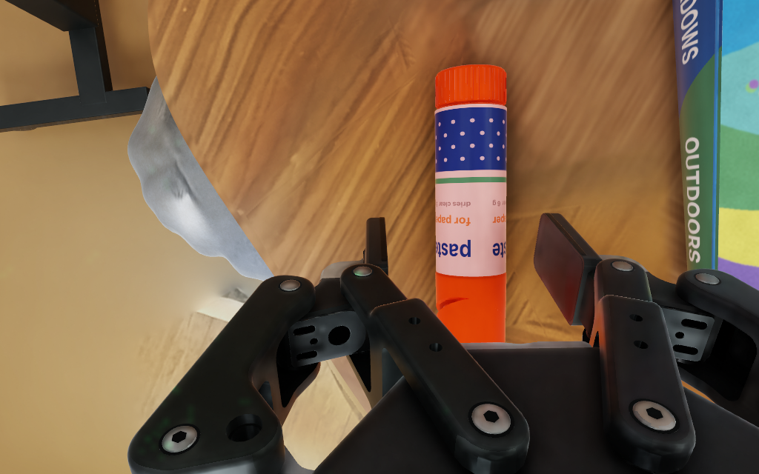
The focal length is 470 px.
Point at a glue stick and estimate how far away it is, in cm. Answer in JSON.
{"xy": [467, 112], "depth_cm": 16.9}
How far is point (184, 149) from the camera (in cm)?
66.5
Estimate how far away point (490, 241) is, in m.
0.174
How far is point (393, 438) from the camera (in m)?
0.078
